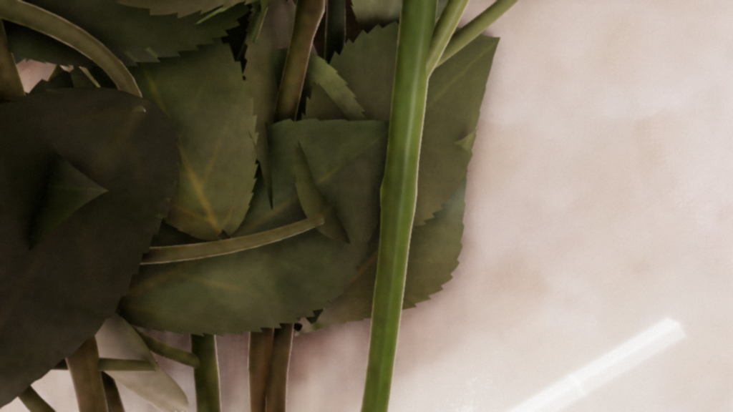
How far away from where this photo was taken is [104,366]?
0.240 ft

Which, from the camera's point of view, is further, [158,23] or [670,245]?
[670,245]

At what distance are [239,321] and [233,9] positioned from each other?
5.0 centimetres

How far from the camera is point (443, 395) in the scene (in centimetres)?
12.0

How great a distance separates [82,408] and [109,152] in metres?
0.046

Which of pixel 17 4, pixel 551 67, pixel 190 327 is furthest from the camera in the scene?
pixel 551 67

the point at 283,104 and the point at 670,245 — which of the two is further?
the point at 670,245

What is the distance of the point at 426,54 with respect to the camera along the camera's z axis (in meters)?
0.060

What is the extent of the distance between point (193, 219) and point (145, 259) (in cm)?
1.3

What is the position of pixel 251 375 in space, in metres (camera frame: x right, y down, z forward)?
(-0.021, 0.031, 0.092)

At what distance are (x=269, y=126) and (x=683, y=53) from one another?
3.76 inches

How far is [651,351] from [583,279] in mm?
25

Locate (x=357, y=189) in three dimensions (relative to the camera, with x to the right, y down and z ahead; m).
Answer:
(-0.001, -0.003, 0.078)

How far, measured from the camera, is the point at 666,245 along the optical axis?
11.7cm

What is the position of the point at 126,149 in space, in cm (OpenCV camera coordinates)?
(-2.5, -0.6, 5.2)

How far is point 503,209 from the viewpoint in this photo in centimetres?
11.5

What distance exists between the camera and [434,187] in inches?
3.82

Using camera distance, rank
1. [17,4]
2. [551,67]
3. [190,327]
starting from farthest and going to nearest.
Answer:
[551,67] > [190,327] > [17,4]

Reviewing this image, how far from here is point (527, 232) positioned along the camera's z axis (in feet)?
0.381

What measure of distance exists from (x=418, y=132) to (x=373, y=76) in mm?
31

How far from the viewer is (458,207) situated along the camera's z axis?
110mm

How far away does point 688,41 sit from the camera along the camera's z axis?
0.368ft

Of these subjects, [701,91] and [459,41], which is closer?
[459,41]
